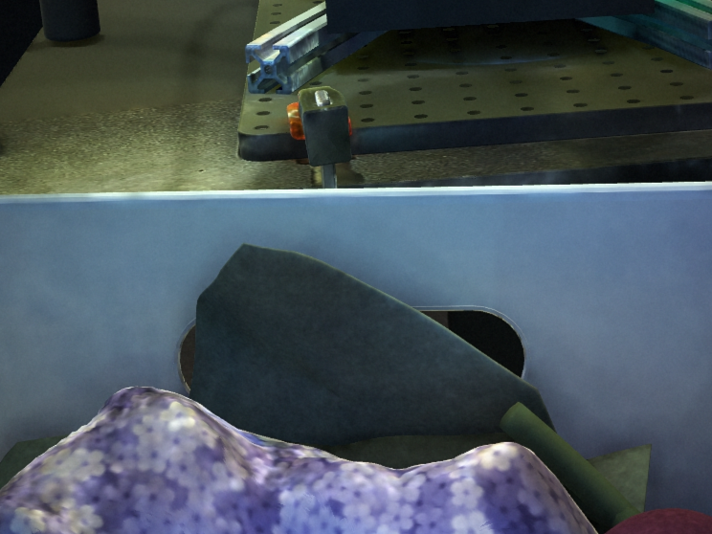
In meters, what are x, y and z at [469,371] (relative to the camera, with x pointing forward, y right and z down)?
(0.448, 0.030, 0.028)

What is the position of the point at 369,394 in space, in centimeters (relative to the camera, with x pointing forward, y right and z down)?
(45.6, 0.4, 3.5)

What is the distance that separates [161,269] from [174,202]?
2.1 centimetres

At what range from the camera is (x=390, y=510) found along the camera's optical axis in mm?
402

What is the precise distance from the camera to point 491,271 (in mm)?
473

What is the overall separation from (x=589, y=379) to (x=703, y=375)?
0.032m

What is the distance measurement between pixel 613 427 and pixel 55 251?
0.168m

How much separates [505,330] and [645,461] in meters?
0.383

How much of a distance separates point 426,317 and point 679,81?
0.425 meters

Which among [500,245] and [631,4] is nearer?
[500,245]

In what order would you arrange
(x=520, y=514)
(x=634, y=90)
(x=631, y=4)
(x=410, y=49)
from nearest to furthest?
(x=520, y=514) → (x=634, y=90) → (x=631, y=4) → (x=410, y=49)

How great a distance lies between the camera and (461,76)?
869mm

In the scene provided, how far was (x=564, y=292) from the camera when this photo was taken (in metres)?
0.473

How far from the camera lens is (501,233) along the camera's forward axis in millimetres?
468

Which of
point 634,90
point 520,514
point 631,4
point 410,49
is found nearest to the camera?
point 520,514

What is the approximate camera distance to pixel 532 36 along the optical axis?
3.078ft

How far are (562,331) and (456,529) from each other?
98mm

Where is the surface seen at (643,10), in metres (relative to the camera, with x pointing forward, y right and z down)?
(0.876, 0.150, -0.134)

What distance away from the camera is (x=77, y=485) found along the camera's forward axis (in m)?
0.404

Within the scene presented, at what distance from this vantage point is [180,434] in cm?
41.1

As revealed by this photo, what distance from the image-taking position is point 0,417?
1.640 ft

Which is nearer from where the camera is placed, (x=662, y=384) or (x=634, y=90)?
(x=662, y=384)

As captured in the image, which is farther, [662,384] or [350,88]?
[350,88]
